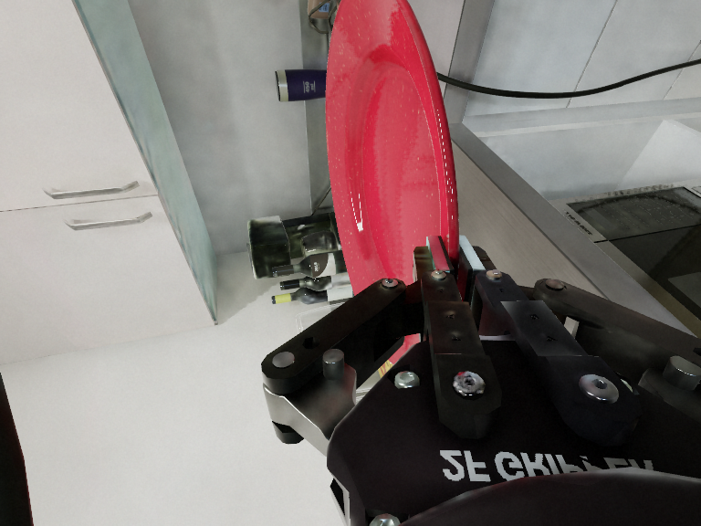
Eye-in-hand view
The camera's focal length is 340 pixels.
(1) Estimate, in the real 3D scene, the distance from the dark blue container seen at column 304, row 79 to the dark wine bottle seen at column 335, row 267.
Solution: 521 mm.
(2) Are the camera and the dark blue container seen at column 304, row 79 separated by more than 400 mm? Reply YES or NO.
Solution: YES.
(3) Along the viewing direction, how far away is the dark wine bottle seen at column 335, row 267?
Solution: 1037 mm.
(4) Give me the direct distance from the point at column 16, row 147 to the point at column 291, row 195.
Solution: 759 mm.
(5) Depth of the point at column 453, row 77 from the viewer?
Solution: 435 mm.
